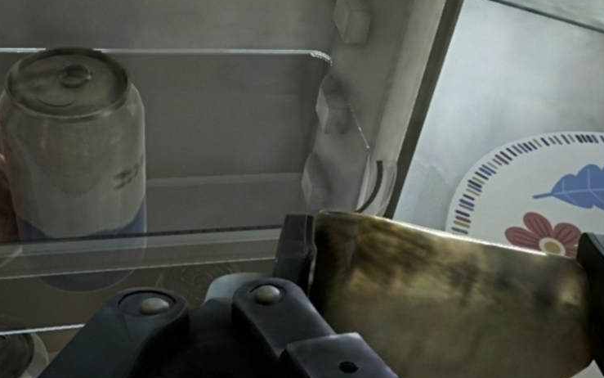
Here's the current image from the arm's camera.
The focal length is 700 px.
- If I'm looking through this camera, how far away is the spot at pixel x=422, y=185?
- Seen from the camera, the spot at pixel x=422, y=185 lies at a depth of 84.3 in.
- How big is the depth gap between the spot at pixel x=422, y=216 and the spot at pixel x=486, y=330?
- The depth offset of the spot at pixel x=422, y=216 relative to the spot at pixel x=486, y=330 is 74.8 in.
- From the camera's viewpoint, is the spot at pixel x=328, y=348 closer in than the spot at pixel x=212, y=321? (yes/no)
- Yes.
